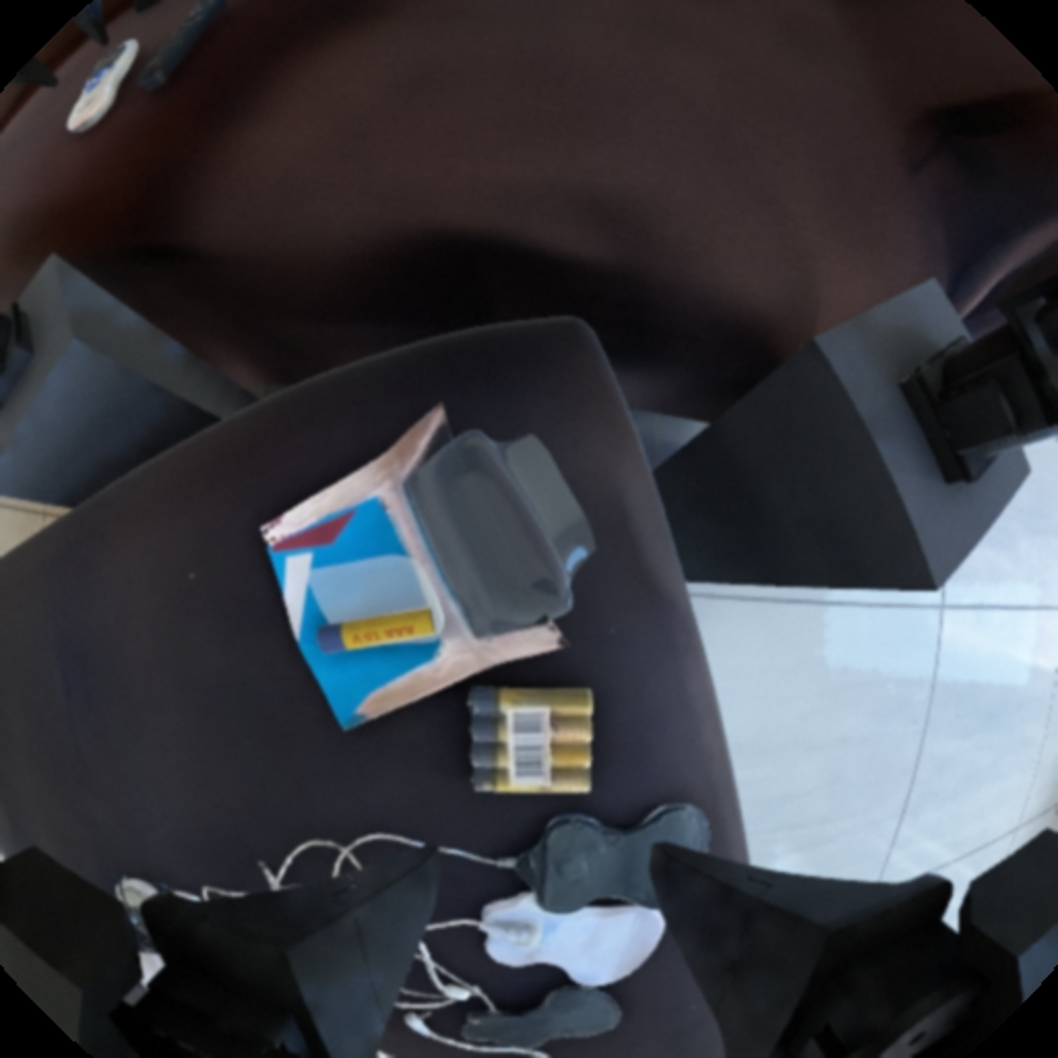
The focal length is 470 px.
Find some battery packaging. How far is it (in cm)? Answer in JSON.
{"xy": [350, 581], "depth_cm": 16.2}
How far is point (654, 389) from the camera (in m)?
0.471
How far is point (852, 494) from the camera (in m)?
0.212
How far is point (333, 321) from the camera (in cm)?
37.4
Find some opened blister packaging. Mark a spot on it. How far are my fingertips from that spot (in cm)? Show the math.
Where the fingertips would meet: pixel (545, 859), depth ~ 10.5 cm
Opened blister packaging: pixel (486, 571), depth ~ 14.1 cm
Forward = object depth - fingertip depth = 14.1 - 10.5 = 3.6 cm
Right of the fingertips ~ -1.7 cm
Down from the fingertips ~ -7.5 cm
Total distance = sqrt(forward**2 + right**2 + down**2) = sqrt(3.6**2 + (-1.7)**2 + (-7.5)**2) = 8.5 cm
